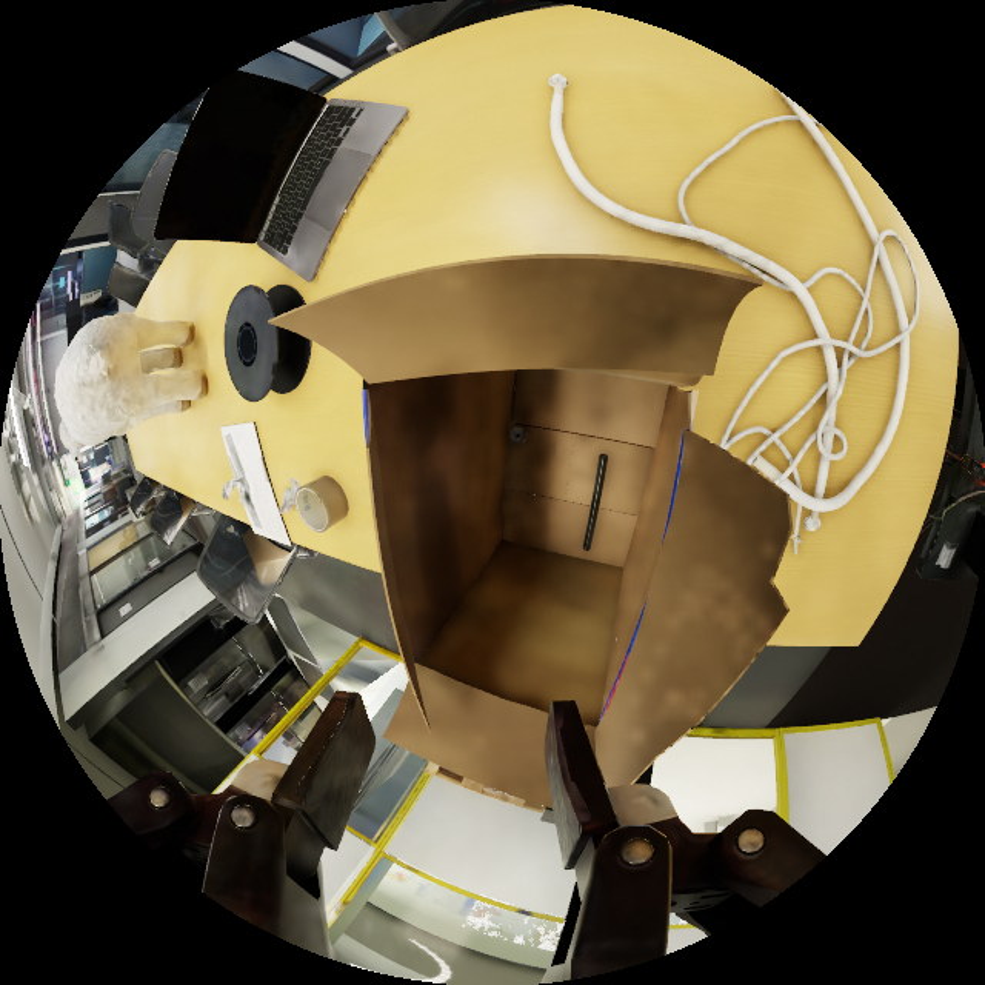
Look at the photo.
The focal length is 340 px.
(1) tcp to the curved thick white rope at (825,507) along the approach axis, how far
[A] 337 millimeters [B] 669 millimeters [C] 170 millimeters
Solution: C
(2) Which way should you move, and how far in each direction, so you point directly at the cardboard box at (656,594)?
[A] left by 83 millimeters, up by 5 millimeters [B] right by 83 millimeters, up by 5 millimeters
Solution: B
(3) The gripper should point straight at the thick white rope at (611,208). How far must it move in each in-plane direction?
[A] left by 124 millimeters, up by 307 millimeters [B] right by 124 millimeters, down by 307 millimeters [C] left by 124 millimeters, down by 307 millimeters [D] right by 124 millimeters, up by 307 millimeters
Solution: D
